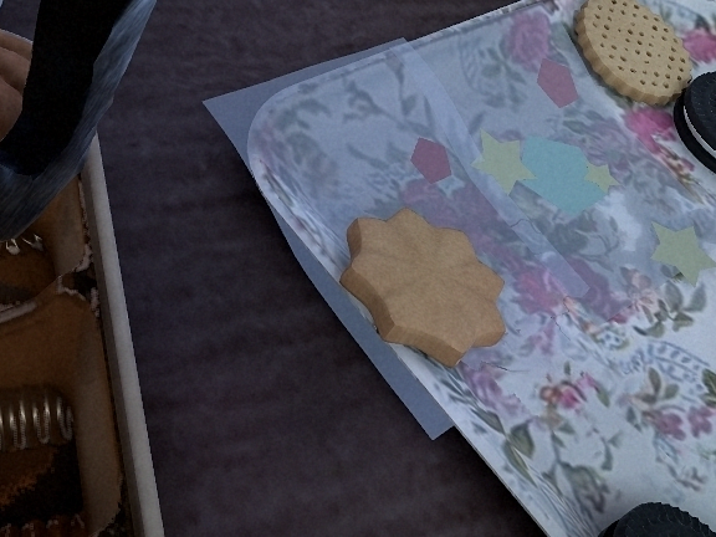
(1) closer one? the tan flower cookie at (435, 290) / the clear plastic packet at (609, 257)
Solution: The tan flower cookie.
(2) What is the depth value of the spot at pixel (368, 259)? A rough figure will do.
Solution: 7 inches.
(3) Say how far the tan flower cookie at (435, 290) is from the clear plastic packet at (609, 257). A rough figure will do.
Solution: 3 inches.
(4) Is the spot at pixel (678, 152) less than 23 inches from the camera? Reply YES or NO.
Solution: YES.
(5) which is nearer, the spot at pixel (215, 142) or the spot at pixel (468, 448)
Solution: The spot at pixel (468, 448).
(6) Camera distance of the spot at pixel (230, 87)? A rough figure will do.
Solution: 9 inches.
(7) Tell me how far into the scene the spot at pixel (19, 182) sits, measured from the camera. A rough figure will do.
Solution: 4 inches.
